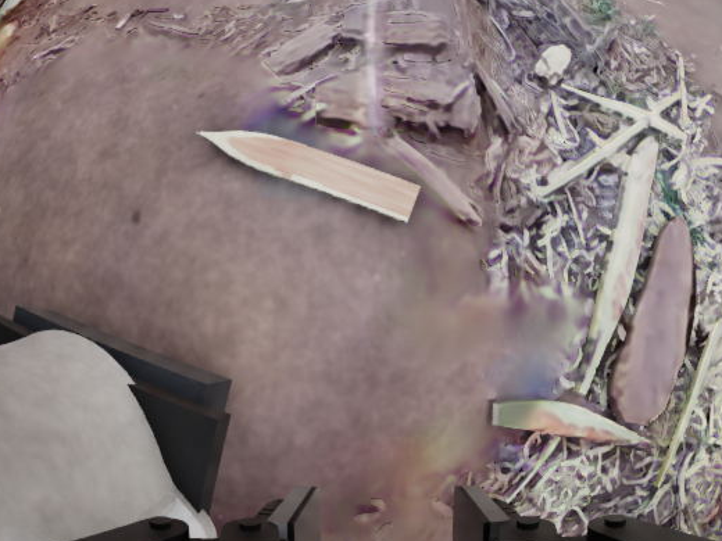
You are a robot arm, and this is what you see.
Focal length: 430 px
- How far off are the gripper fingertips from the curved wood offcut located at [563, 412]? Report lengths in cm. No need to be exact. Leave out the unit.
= 21
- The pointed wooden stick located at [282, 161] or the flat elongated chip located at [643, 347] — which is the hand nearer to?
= pointed wooden stick
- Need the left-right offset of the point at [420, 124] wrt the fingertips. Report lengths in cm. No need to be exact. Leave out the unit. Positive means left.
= -2
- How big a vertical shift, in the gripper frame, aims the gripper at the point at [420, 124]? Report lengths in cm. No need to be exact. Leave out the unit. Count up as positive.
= +20
